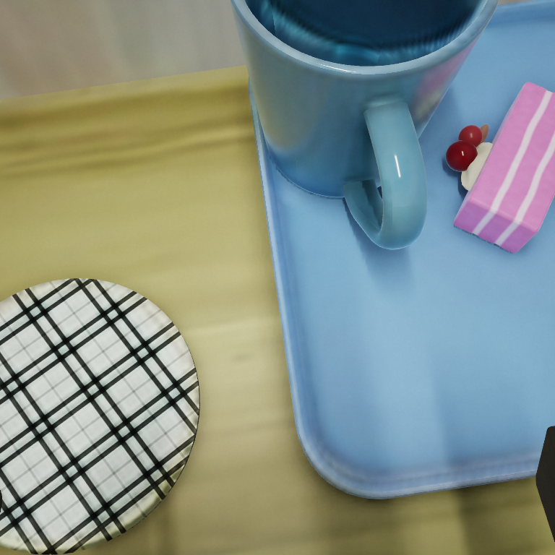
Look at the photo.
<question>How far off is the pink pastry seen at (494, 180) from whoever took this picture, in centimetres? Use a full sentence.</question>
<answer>From the lens, the pink pastry seen at (494, 180) is about 24.3 cm away.</answer>
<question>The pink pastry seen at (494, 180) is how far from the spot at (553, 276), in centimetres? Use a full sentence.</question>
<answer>The distance from the spot at (553, 276) to the pink pastry seen at (494, 180) is 5.1 cm.</answer>
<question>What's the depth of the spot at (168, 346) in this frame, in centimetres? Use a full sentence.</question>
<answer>In camera coordinates, the spot at (168, 346) has a depth of 25.0 cm.</answer>
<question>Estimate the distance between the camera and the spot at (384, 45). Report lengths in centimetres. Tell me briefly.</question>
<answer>The spot at (384, 45) is at a depth of 26.1 cm.</answer>
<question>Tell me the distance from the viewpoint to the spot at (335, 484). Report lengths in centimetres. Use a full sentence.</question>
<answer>The distance from the camera to the spot at (335, 484) comes out to 22.3 cm.</answer>
